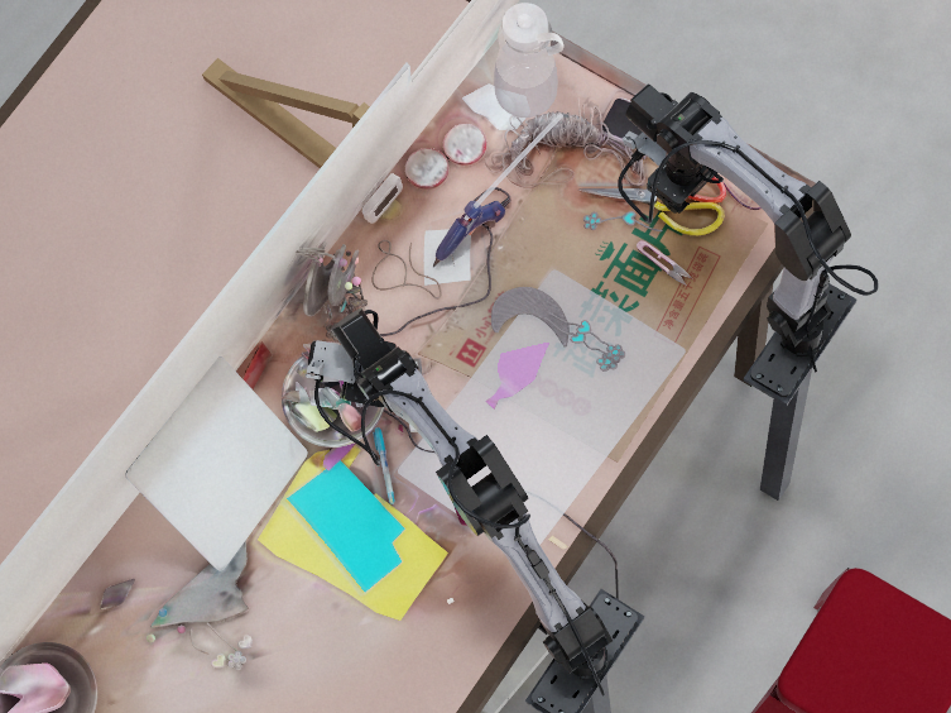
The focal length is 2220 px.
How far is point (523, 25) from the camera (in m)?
3.486
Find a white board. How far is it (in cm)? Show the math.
Location: (239, 459)
Endpoints: (171, 524), (267, 405)
Size in the image = sqrt((267 - 171)^2 + (524 - 405)^2) = 153 px
Physical size ≈ 23.8 cm
Distance from the camera = focal length * physical size / size in the image = 2220 * 23.8 / 153 = 345.3 cm
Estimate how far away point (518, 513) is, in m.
3.159
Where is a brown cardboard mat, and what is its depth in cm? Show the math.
Location: (524, 257)
Endpoints: (503, 232), (689, 349)
Size in the image = sqrt((689 - 503)^2 + (349 - 232)^2) = 220 px
Physical size ≈ 36.2 cm
Distance from the camera = focal length * physical size / size in the image = 2220 * 36.2 / 220 = 365.3 cm
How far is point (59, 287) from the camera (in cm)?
367.9
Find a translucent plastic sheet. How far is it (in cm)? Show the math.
Location: (560, 422)
Endpoints: (490, 354), (613, 447)
Size in the image = sqrt((613 - 490)^2 + (447 - 354)^2) = 154 px
Physical size ≈ 25.2 cm
Distance from the camera = focal length * physical size / size in the image = 2220 * 25.2 / 154 = 363.3 cm
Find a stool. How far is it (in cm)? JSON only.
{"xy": [863, 682], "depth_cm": 370.9}
